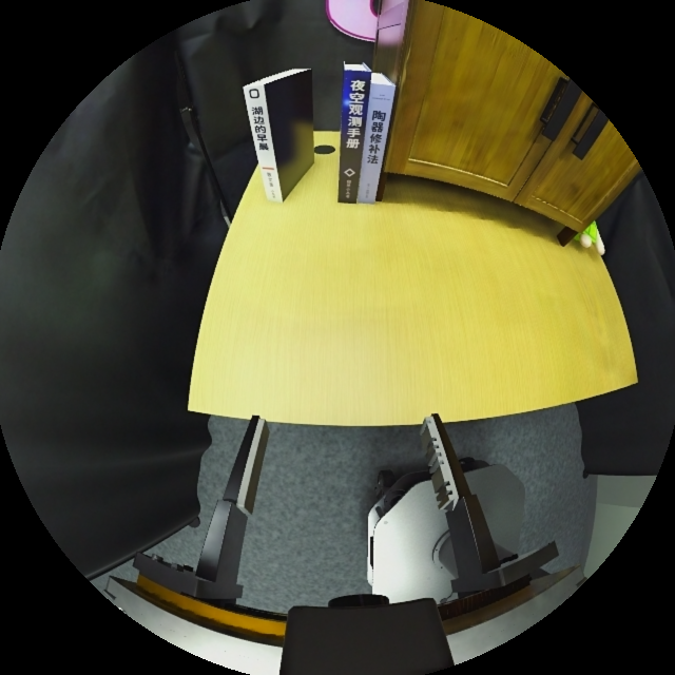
**Question:** The light grey book at (x=378, y=113) — depth, in millimeters?
**Answer:** ~237 millimetres

**Question:** distance camera the dark book at (x=362, y=78)
In millimeters, please.
**Answer:** ~182 millimetres

**Question:** Are the camera and the spot at (x=312, y=317) separated by more than 560 millimetres? (yes/no)
**Answer:** no

**Question:** What's the range from the camera to the spot at (x=417, y=122), in millimeters?
**Answer:** ~242 millimetres

**Question:** Quick one: depth of the spot at (x=380, y=569), in millimeters?
**Answer:** ~481 millimetres

**Question:** I want to know how far the spot at (x=380, y=569) is from the spot at (x=455, y=572). In millimeters, please.
**Answer:** ~231 millimetres

**Question:** distance camera the spot at (x=455, y=572)
In millimeters, please.
**Answer:** ~367 millimetres

**Question:** Tell me how much more distant the spot at (x=537, y=314) is than the spot at (x=212, y=412). In millimeters, please.
**Answer:** ~65 millimetres

